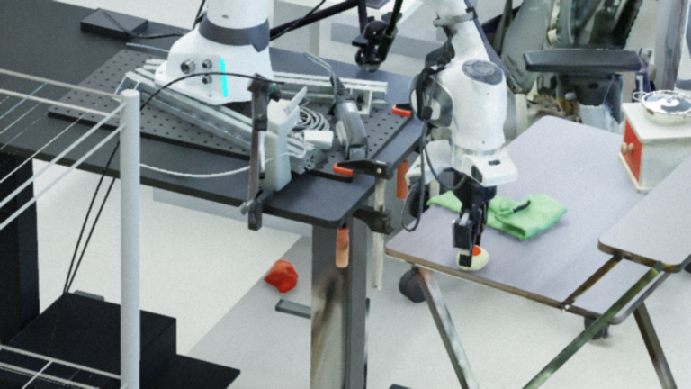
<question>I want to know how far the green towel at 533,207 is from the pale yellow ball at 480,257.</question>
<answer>~0.22 m.</answer>
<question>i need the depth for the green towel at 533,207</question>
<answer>~4.58 m.</answer>
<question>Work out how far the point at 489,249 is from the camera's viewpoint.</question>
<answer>~4.48 m.</answer>
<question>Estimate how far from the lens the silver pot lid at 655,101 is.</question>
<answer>~4.70 m.</answer>
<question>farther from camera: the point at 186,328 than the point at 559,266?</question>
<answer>Yes.</answer>
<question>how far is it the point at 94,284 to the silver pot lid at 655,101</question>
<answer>~1.58 m.</answer>
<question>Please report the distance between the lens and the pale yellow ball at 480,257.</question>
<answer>~4.41 m.</answer>
